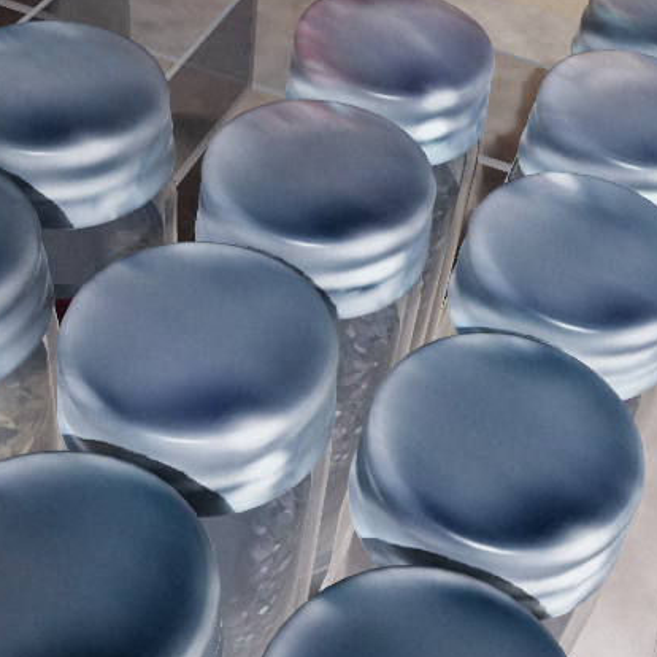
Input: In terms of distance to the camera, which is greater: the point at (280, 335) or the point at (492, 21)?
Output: the point at (492, 21)
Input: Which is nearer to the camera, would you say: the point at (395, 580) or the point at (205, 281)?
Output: the point at (395, 580)
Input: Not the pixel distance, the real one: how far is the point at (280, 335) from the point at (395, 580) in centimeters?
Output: approx. 4.4 cm
